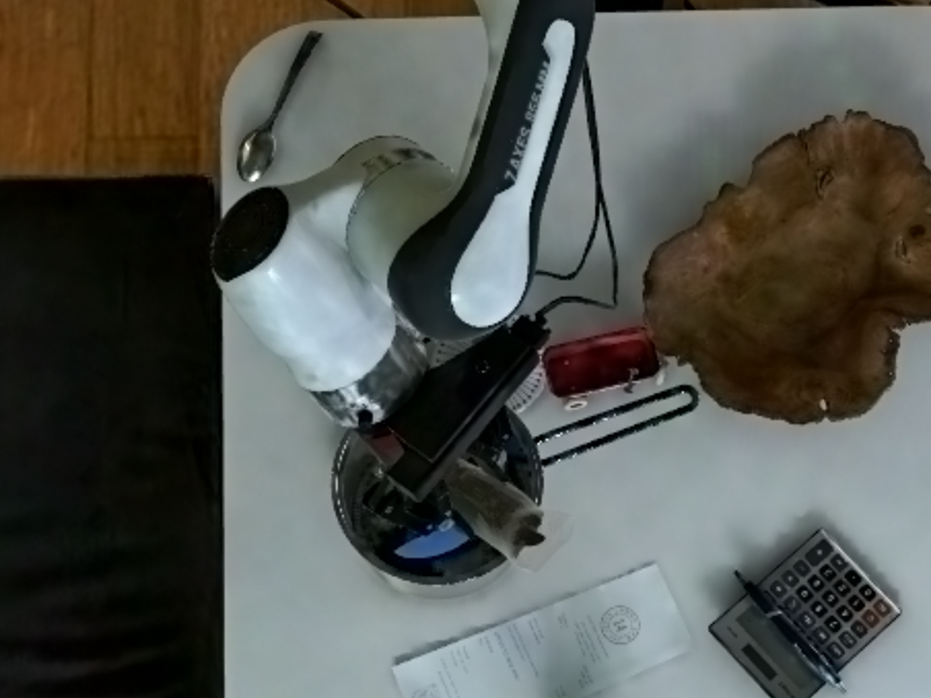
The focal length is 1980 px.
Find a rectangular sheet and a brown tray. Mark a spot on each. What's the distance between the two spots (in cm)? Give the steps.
Rectangular sheet: at (596, 657), depth ≈ 168.6 cm
Brown tray: at (831, 299), depth ≈ 177.9 cm
Offset across the image ≈ 37.8 cm
Depth offset = 177.9 - 168.6 = 9.3 cm
Distance = √(offset across the image² + depth offset²) = √(37.8² + 9.3²) = 38.9 cm
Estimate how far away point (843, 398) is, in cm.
171.4
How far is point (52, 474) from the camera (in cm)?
192.0
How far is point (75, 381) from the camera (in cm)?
194.7
